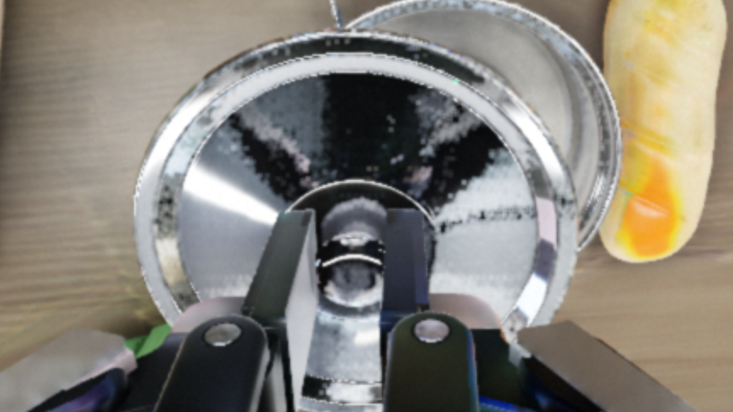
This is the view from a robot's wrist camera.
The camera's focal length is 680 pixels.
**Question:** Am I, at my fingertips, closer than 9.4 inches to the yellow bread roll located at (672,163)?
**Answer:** yep

